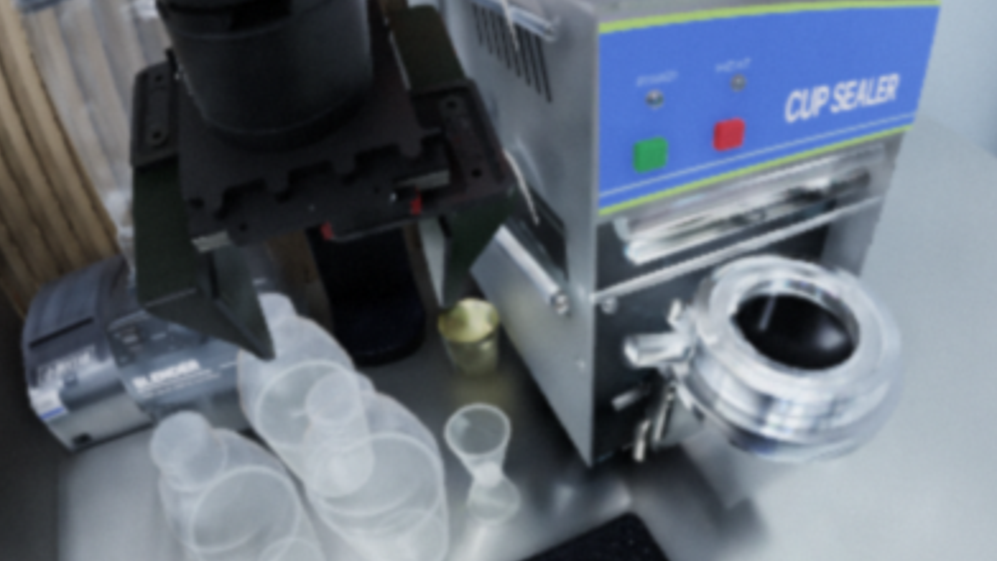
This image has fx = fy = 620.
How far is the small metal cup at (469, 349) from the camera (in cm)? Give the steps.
True span ≈ 7.8 cm
Opposite edges: (469, 298), (469, 379)
Span in the image = 379 - 298 = 81 px
Depth = focal length × true span / span in the image = 620 × 7.8 / 81 = 59.7 cm
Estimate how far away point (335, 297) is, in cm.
63.9
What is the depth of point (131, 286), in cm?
45.6
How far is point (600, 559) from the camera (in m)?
0.443
